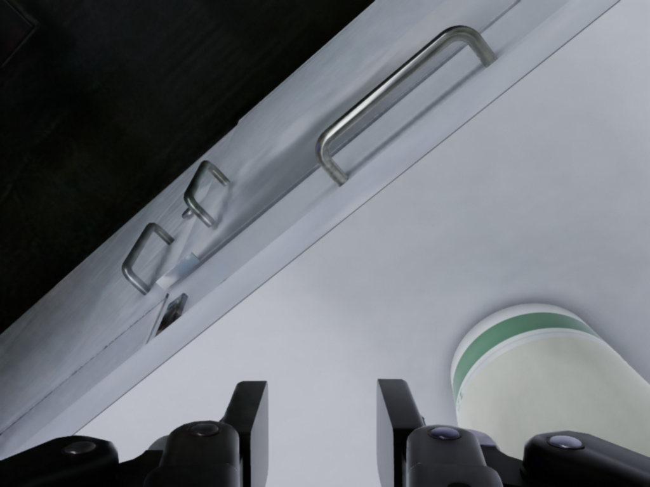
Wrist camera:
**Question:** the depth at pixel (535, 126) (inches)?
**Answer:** 8.9

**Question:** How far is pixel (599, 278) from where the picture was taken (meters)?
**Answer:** 0.252

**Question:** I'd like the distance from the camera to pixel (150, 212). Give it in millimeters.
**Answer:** 919

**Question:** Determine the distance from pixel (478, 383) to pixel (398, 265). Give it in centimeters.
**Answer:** 5.2

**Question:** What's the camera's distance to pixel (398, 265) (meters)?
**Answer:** 0.247

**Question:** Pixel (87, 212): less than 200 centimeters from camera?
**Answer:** yes

